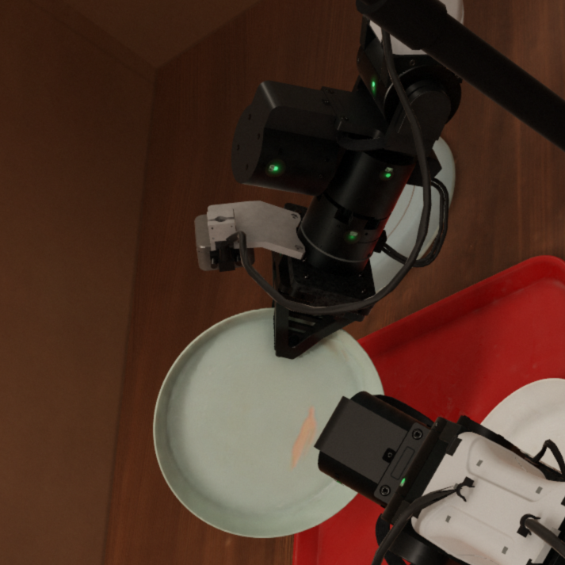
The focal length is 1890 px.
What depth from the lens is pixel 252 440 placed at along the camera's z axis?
4.839ft

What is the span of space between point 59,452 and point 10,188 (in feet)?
0.95

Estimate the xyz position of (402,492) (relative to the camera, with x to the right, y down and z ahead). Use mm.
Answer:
(67, 117, 1048)

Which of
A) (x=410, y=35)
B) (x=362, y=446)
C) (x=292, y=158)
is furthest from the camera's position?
(x=292, y=158)

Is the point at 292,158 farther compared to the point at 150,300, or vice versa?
the point at 150,300

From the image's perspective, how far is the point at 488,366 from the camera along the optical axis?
156.6cm

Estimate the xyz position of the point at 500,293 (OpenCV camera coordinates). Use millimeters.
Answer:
(184, 9, 1591)

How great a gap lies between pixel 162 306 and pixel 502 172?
453 millimetres

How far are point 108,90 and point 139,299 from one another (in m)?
0.27

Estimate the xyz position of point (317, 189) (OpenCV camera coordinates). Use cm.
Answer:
(2.5, -6.6, 134.2)

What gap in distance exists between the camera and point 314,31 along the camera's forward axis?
201.5cm

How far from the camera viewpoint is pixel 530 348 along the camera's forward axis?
5.053ft

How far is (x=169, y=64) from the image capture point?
220.6cm

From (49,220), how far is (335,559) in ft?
1.86

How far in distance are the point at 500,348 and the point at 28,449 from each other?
506 millimetres

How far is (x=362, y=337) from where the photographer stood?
170.9 centimetres

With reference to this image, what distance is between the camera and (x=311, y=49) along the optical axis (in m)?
2.00

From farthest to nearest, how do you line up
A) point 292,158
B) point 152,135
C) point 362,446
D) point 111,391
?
point 152,135 > point 111,391 > point 292,158 > point 362,446

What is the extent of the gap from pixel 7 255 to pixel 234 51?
0.38 m

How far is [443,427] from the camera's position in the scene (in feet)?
3.44

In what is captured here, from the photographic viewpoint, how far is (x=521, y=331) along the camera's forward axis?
1.56 metres

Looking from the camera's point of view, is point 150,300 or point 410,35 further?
point 150,300

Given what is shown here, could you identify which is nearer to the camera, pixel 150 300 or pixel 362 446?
pixel 362 446
